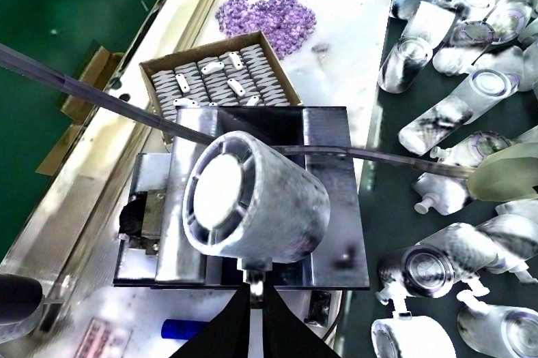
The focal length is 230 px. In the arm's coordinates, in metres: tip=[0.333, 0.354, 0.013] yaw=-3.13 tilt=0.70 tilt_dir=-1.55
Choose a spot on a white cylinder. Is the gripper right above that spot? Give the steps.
White cylinder: pixel (487, 88)
Spot straight below the gripper: (256, 288)
Gap right in the image ≈ 0.299 m
Gap up in the image ≈ 0.255 m
Image right, in the arm's axes = (cos(yaw), sin(yaw)) = (cos(-3.13), sin(-3.13)) = (-1.000, -0.012)
Image up, in the arm's axes = (-sin(yaw), cos(yaw)) = (0.012, -1.000)
Move = gap right × image right + gap up × image up = 0.299 × (-1.000, -0.012) + 0.255 × (0.012, -1.000) = (-0.296, -0.259) m
Target = tip + move = (0.333, 0.354) + (-0.296, -0.259) = (0.037, 0.095) m
Length of the move = √((-0.296)² + (-0.259)²) = 0.393 m
Lined up (within 0.02 m)? 0.393 ≥ 0.02, so no
